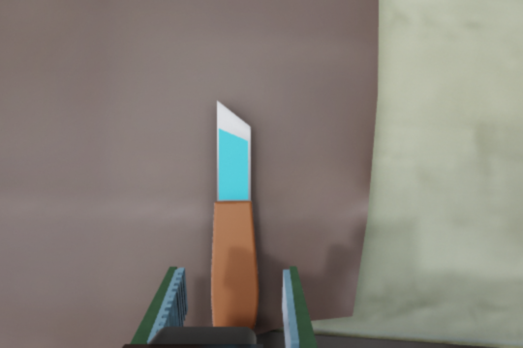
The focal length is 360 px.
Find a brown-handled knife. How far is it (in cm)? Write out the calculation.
Position in the image: (239, 290)
Edge pixels: (214, 215), (252, 215)
Apparent span = 252 - 214 = 38 px
Actual span ~ 2.3 cm
Depth = focal length * actual span / apparent span = 360 * 2.3 / 38 = 21.8 cm
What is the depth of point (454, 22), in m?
0.228
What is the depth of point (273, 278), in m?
0.223
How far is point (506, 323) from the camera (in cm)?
23.1
